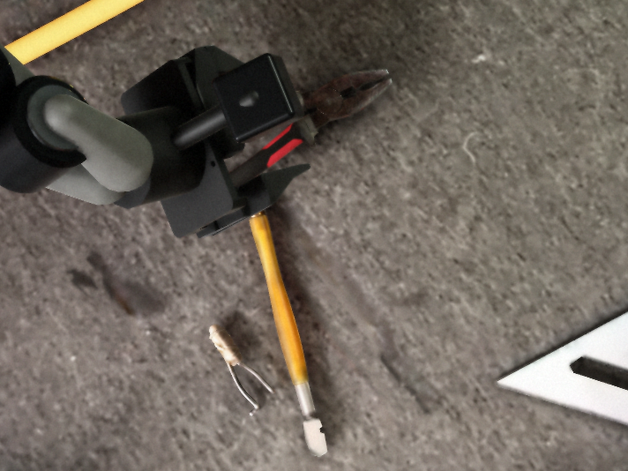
How distant is the red handled pliers near (x=327, y=108) from the point at (x=381, y=32)? Give it in m. Just the number. 0.069
Quick one: depth of the small beige wrapped wire near (x=234, y=354)? Give it in m. Just the number. 1.029
distance from camera to the red handled pliers near (x=327, y=108)? Give it in m. Just the number. 1.037
How far back from the lens is the point at (x=484, y=161)? Give it in m. Just the number. 1.045
